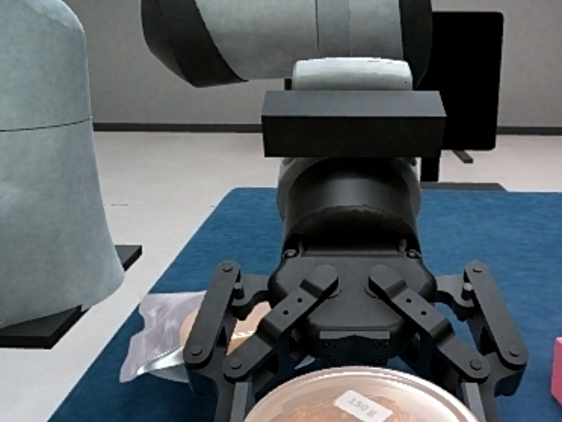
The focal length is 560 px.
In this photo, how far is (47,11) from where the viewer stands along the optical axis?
1.298 feet

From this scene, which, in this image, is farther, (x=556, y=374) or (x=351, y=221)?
(x=556, y=374)

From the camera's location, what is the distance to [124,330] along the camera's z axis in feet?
1.388

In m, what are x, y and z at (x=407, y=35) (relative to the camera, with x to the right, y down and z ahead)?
(0.076, -0.105, 0.320)

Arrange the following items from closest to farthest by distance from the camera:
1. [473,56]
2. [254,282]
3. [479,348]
1. [479,348]
2. [254,282]
3. [473,56]

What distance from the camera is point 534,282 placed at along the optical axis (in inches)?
18.63

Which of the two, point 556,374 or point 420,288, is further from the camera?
point 556,374

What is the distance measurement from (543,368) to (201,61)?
288 millimetres

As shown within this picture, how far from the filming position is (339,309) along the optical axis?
263 mm

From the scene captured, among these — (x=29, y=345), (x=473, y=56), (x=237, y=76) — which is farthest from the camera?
(x=473, y=56)

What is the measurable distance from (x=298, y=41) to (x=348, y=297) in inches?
5.98

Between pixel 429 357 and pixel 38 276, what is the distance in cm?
29.8

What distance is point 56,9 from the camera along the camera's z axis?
0.403 metres

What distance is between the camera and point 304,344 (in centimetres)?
26.4

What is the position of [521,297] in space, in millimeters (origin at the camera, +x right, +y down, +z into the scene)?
(197, 70, 448)

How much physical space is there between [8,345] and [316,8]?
0.306 metres

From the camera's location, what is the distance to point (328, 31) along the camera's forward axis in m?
0.316

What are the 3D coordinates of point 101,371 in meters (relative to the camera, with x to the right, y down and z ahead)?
(-0.111, 0.099, 0.375)

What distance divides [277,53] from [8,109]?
0.197 meters

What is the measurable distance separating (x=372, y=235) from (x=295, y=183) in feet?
0.194

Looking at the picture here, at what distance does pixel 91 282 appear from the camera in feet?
1.497

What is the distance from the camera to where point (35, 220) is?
0.421 m
